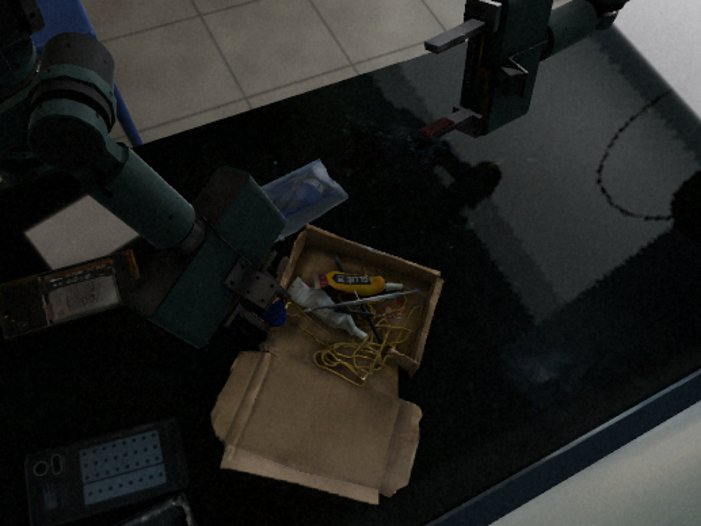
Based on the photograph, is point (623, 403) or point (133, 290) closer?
point (133, 290)

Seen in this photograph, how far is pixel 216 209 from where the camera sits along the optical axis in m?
0.487

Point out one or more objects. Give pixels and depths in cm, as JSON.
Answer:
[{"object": "phone back cover", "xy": [86, 481], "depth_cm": 55.0}, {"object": "cardboard box", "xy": [316, 450], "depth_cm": 57.3}, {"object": "open phone", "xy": [22, 301], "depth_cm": 61.1}]

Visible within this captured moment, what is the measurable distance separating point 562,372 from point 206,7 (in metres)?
1.824

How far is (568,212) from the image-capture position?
797 mm

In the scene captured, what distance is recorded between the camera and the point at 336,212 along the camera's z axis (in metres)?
0.739

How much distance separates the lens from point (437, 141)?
0.815 metres

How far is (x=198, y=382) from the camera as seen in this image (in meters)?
0.614

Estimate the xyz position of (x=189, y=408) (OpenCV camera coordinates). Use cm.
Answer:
(-17.9, 16.0, 60.0)

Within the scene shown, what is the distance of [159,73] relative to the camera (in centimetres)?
182.0

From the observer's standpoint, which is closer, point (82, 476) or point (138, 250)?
point (82, 476)

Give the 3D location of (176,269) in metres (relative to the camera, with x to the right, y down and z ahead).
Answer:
(-0.151, 0.005, 0.470)

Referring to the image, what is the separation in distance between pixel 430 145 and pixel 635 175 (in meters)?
0.298

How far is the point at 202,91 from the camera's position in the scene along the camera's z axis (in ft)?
5.960

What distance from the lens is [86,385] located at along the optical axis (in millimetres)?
591

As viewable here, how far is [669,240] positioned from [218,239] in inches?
24.84

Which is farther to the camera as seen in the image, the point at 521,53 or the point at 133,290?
the point at 521,53

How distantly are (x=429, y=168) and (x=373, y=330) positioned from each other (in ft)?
0.853
